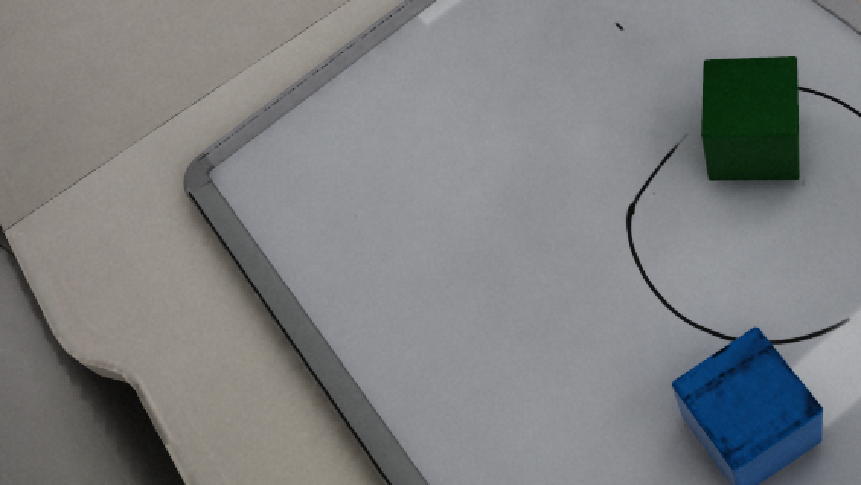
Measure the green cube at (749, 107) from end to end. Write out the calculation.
Real size ≈ 6.5 cm
Edge pixels: (748, 58), (751, 179)
Apparent size = sqrt((751 - 748)^2 + (179 - 58)^2) = 121 px
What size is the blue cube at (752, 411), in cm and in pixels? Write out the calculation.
Real size ≈ 6.4 cm
Edge pixels: (713, 355), (788, 464)
Apparent size = sqrt((788 - 713)^2 + (464 - 355)^2) = 132 px
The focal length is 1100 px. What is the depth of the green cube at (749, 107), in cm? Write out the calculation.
Depth = focal length * real size / apparent size = 1100 * 6.5 / 121 = 59.1 cm
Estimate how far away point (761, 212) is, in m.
0.584
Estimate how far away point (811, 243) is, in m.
0.569
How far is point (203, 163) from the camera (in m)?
0.691
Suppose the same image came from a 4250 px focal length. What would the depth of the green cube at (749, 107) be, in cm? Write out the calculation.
Depth = focal length * real size / apparent size = 4250 * 6.5 / 121 = 228.3 cm
